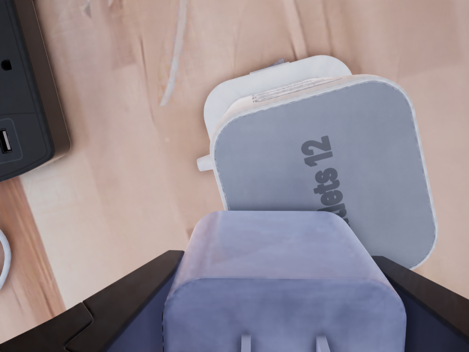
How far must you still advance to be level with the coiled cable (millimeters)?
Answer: 162
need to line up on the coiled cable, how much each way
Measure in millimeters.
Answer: 162 to the left / 95 down
